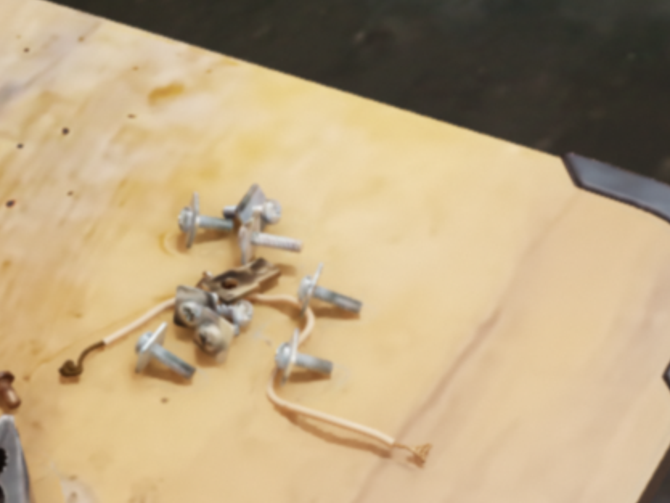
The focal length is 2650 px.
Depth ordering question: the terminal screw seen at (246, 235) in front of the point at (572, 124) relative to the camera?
yes
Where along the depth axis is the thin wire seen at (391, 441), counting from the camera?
~72.7 cm
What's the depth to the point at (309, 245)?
~78.8 cm
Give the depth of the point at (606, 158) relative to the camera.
~178.7 cm
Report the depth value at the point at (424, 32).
~189.2 cm
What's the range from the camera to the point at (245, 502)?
~72.3 cm
